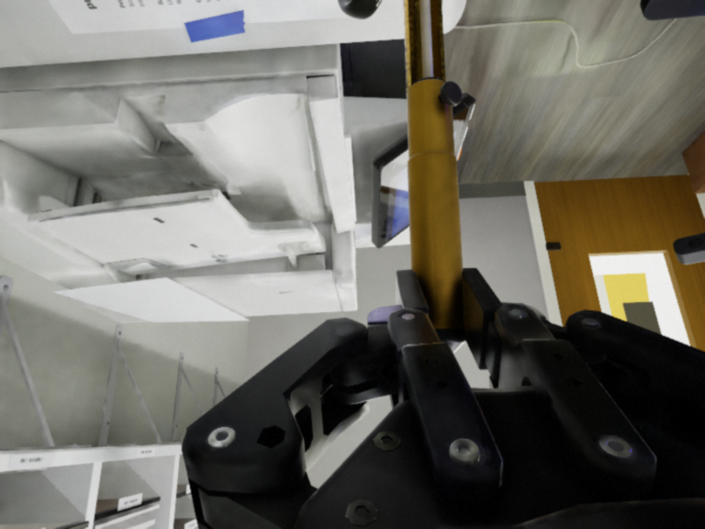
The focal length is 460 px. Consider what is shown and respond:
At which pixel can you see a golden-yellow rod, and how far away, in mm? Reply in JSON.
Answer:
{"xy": [442, 232], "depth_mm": 166}

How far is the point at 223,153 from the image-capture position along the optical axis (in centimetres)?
56.7

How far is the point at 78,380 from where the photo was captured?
3.318ft

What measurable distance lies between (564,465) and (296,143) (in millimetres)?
541

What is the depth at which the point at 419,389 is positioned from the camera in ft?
0.30

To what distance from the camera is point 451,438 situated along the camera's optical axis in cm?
8.1

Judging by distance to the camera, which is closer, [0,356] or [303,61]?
[303,61]

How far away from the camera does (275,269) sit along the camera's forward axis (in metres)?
0.77

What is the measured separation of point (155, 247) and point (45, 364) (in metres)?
0.50

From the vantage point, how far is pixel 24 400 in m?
0.85

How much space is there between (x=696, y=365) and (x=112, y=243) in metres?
0.63

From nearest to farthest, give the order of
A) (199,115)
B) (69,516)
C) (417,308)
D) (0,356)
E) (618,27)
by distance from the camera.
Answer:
1. (417,308)
2. (199,115)
3. (69,516)
4. (0,356)
5. (618,27)

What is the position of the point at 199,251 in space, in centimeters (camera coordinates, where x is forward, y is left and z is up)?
(66.6, 22.4, 1.9)

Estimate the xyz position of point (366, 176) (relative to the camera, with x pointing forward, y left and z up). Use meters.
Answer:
(0.748, -0.023, 0.144)

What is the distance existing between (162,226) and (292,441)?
1.725ft

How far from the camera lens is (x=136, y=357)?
1.27 metres

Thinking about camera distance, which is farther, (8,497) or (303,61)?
(8,497)

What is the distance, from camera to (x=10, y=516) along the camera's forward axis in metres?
0.53
